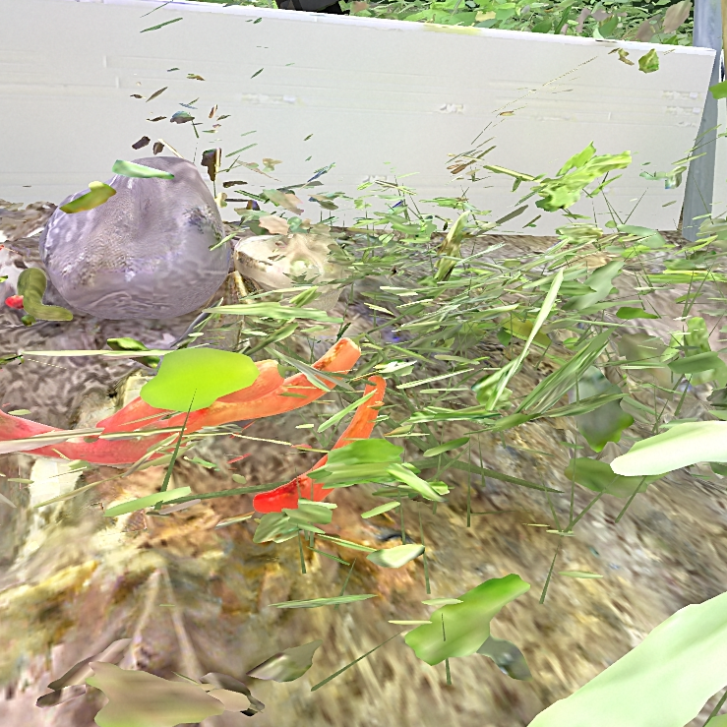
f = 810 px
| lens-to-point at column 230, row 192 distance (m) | 0.763 |
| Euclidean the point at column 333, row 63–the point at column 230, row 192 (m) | 0.155 |
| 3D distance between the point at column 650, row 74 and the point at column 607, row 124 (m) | 0.073 |
